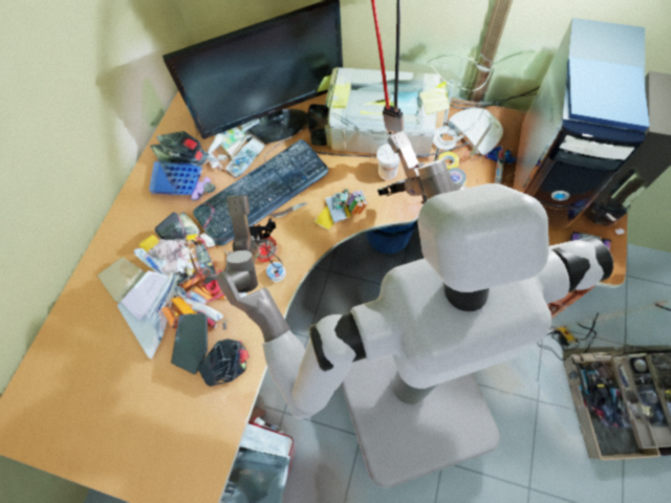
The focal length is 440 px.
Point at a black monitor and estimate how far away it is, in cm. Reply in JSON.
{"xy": [284, 56], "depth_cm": 135.4}
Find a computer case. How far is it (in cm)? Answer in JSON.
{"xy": [561, 147], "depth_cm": 104.9}
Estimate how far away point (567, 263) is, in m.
0.780
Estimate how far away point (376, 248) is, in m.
2.118
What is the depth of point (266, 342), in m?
1.002
